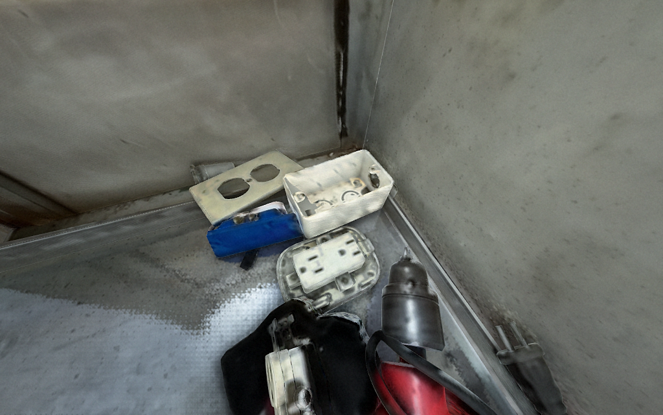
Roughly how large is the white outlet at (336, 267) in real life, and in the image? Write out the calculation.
Physical size ≈ 10.0 cm
Opposite edges: (280, 290), (374, 253)
Size in pixels = √((374 − 280)² + (290 − 253)²) = 101 px
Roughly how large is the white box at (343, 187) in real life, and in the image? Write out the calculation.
Physical size ≈ 11.0 cm
Opposite edges: (291, 209), (385, 171)
Size in pixels = √((385 − 291)² + (209 − 171)²) = 101 px
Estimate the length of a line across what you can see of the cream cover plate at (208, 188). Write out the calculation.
Physical size ≈ 11.3 cm
Opposite edges: (201, 208), (288, 158)
Size in pixels = √((288 − 201)² + (208 − 158)²) = 100 px
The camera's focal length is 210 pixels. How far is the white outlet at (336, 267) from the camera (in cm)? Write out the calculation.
Depth = focal length × physical size ÷ size in pixels = 210 × 10.0 ÷ 101 = 20.8 cm
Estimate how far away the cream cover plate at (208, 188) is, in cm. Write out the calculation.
Depth = focal length × physical size ÷ size in pixels = 210 × 11.3 ÷ 100 = 23.7 cm
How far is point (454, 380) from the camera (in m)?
0.113
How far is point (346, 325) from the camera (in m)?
0.159
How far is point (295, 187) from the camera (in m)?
0.237
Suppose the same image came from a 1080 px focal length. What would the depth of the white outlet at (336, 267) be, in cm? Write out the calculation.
Depth = focal length × physical size ÷ size in pixels = 1080 × 10.0 ÷ 101 = 106.9 cm
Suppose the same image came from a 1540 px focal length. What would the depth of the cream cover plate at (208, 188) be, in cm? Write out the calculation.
Depth = focal length × physical size ÷ size in pixels = 1540 × 11.3 ÷ 100 = 174.0 cm
